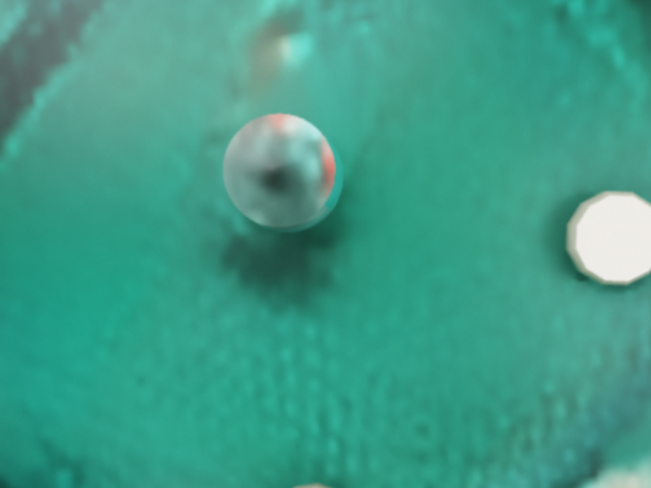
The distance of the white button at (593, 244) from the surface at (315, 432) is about 6 cm.
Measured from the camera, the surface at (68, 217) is 12 cm away.
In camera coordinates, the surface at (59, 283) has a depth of 12 cm.
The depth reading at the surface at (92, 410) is 12 cm.
